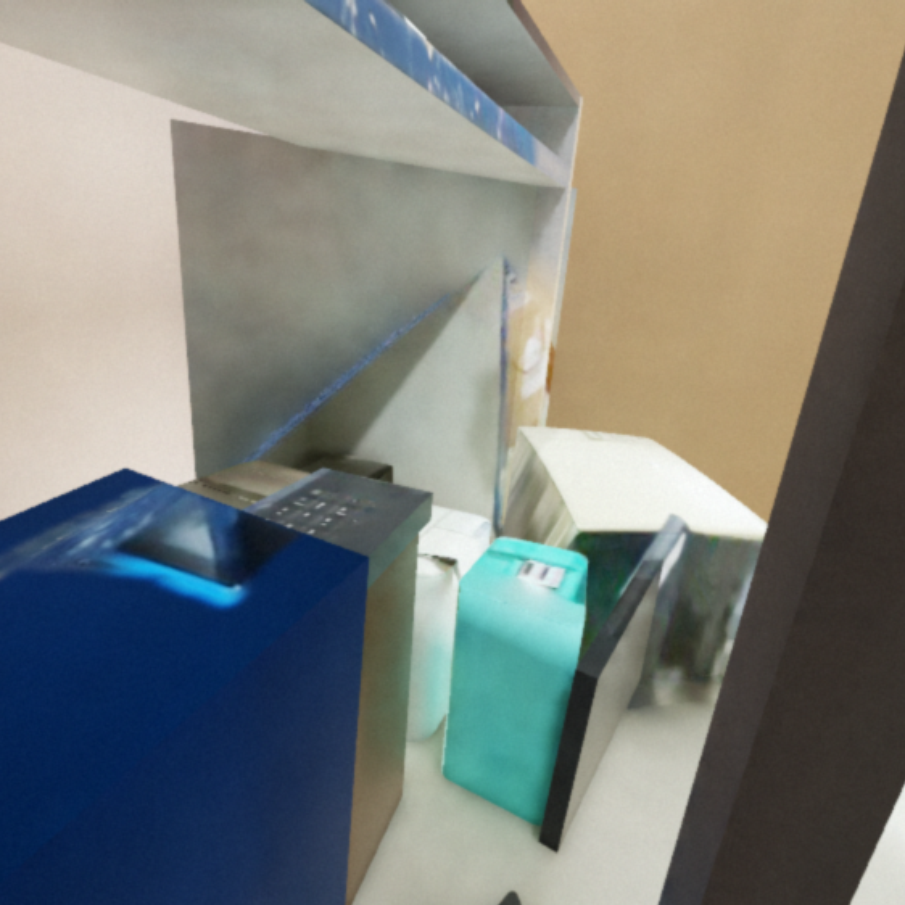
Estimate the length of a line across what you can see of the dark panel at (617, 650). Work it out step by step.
True span ≈ 28.8 cm
Edge pixels: (544, 811), (660, 559)
Apparent span = √((660 - 544)² + (811 - 559)²) = 277 px
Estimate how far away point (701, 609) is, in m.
0.728
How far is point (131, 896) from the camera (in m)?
0.194
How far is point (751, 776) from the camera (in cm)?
17.3
